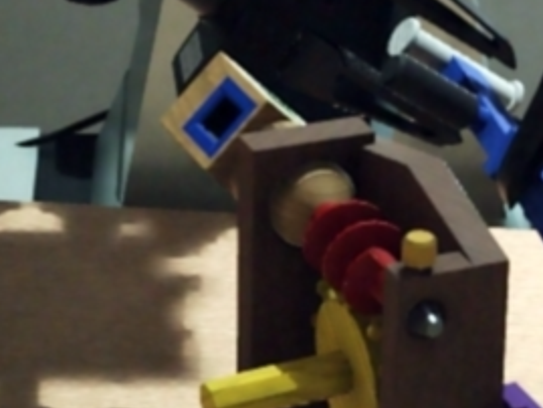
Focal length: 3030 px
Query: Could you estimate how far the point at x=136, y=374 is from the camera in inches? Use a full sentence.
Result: The z-distance from the camera to the point at x=136, y=374 is 43.9 in.
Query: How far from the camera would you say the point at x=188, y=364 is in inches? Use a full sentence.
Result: The z-distance from the camera to the point at x=188, y=364 is 44.2 in.
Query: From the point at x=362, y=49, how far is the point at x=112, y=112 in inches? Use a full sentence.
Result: The vector from the point at x=362, y=49 to the point at x=112, y=112 has a length of 5.0 in.
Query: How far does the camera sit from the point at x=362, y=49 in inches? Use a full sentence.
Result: From the viewpoint of this photo, the point at x=362, y=49 is 52.2 in away.
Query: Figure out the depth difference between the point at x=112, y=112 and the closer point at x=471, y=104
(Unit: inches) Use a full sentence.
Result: The offset in depth of the point at x=112, y=112 relative to the point at x=471, y=104 is 14.5 in.
